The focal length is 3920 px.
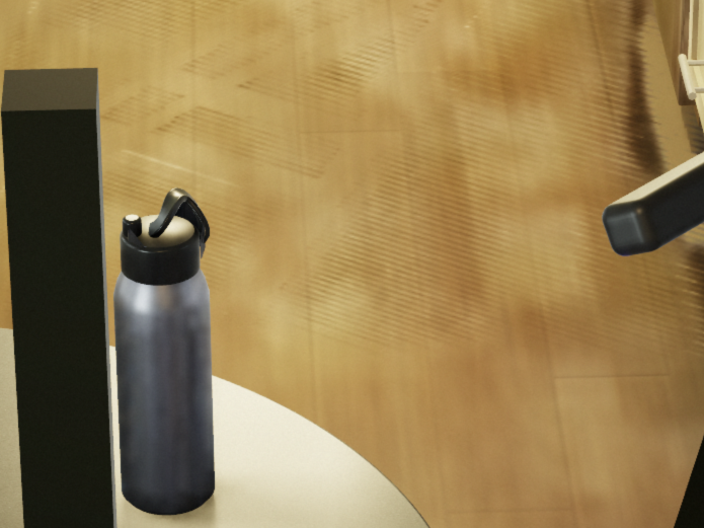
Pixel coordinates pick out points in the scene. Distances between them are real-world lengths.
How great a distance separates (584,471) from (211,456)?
5.105 feet

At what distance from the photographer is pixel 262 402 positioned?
3480mm

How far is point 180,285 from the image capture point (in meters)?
3.219

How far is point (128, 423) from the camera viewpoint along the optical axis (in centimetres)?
328.3

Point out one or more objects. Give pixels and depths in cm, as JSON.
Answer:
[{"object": "grey water bottle", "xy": [163, 441], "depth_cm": 327.5}]

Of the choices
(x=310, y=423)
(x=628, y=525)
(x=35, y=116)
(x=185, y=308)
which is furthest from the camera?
(x=628, y=525)

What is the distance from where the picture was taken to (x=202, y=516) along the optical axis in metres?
3.315

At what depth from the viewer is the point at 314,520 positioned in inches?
130.26

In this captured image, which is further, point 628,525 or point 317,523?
point 628,525

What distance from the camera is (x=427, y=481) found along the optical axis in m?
4.796

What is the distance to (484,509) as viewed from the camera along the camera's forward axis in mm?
4740

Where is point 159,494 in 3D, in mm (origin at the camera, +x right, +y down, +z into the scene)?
(-162, 194, 3300)

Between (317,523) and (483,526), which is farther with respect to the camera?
(483,526)

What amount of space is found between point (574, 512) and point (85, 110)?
2930 mm

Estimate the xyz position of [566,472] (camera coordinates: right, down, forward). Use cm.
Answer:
(26.3, 25.6, 481.3)

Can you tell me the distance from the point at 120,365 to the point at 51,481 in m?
1.316

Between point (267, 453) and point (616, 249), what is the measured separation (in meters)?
1.311

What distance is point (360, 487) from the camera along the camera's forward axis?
335.4 cm
